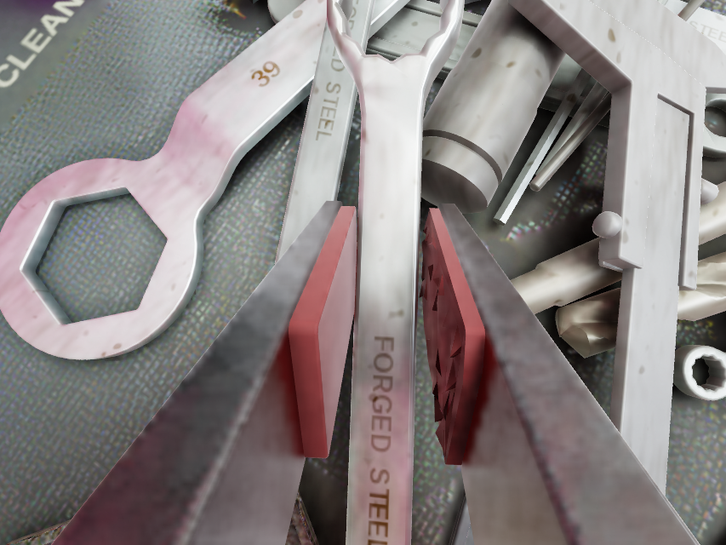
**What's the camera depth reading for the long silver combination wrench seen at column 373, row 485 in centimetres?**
around 7.3 centimeters

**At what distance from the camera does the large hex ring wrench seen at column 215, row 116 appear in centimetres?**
around 10.3 centimeters

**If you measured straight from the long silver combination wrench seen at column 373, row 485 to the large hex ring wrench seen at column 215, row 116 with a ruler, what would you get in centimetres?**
around 10.3 centimeters

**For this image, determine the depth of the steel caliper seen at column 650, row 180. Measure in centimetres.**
around 8.3 centimeters

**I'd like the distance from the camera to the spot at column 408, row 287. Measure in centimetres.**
around 7.2 centimeters

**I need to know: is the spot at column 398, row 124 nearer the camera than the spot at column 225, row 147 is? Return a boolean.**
true

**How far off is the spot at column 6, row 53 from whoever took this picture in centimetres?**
around 12.8 centimeters

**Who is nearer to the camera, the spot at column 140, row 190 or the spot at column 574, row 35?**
the spot at column 574, row 35

